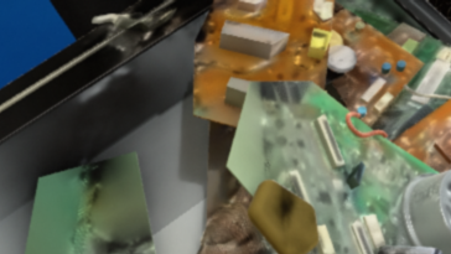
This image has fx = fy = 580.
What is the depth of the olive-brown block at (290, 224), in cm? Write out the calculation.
Physical size: about 5.4 cm
Endpoints: (258, 185), (311, 250)
Size in the image = sqrt((311 - 258)^2 + (250 - 185)^2) = 84 px
Depth = focal length * physical size / size in the image = 580 * 5.4 / 84 = 37.3 cm
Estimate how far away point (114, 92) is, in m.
0.572
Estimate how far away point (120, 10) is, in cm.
113.6
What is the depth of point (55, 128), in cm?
56.0
